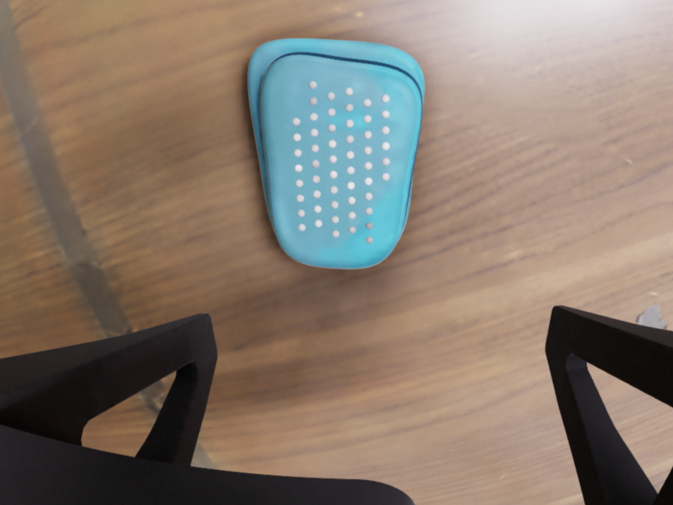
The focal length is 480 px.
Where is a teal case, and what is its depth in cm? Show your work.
Location: (331, 152)
Endpoints: (325, 267), (338, 39)
Span in the image = sqrt((338 - 325)^2 + (267 - 39)^2) = 228 px
Actual span: about 8.6 cm
Distance from the camera = focal length * actual span / span in the image = 480 * 8.6 / 228 = 18.1 cm
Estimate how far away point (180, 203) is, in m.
0.197
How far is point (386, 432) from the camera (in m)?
0.237
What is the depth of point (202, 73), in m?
0.181
